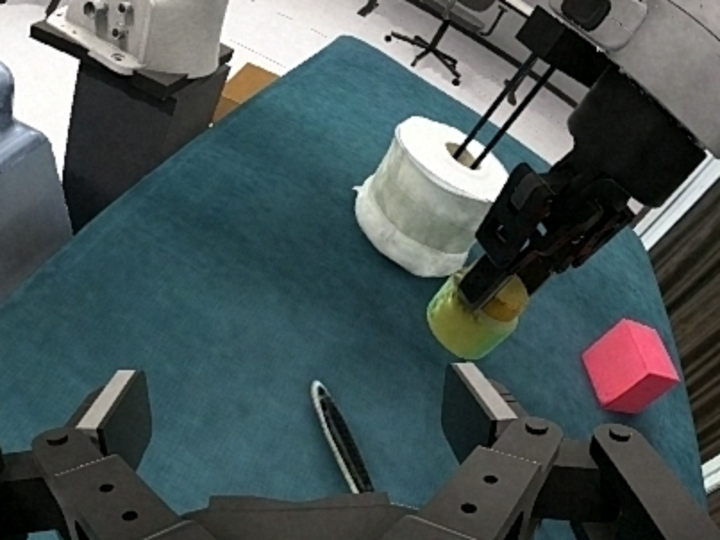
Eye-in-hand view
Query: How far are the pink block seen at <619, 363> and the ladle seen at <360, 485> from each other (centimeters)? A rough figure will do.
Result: Approx. 35 cm
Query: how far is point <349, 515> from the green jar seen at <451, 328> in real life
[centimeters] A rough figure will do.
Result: Approx. 28 cm
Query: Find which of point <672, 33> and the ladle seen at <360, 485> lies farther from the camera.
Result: The ladle seen at <360, 485>
